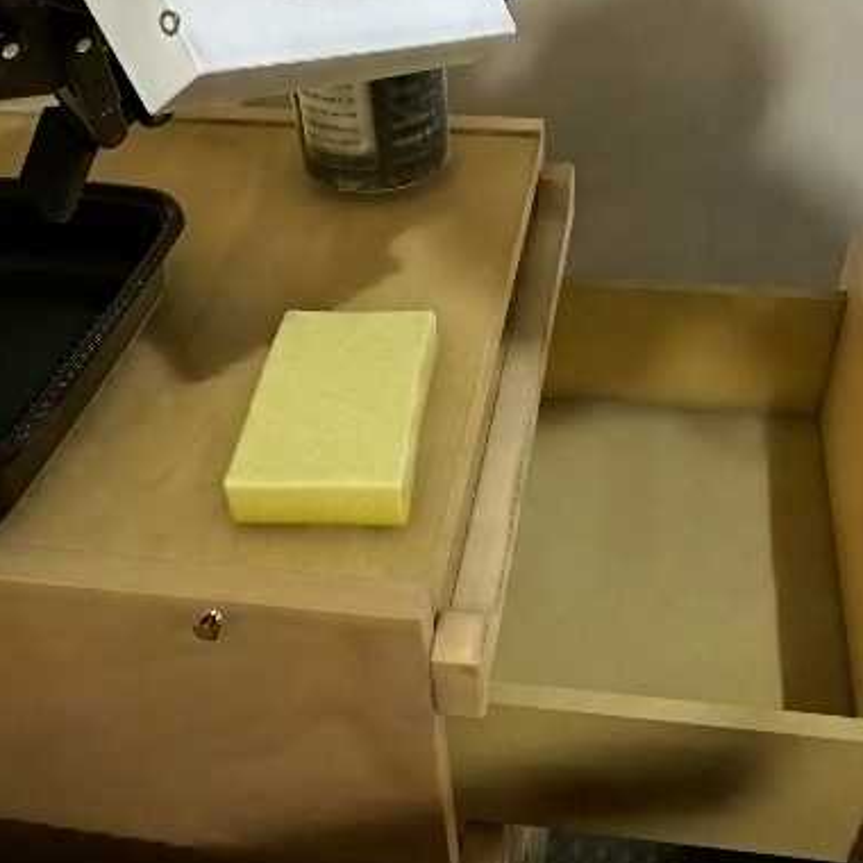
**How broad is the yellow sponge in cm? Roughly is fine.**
7

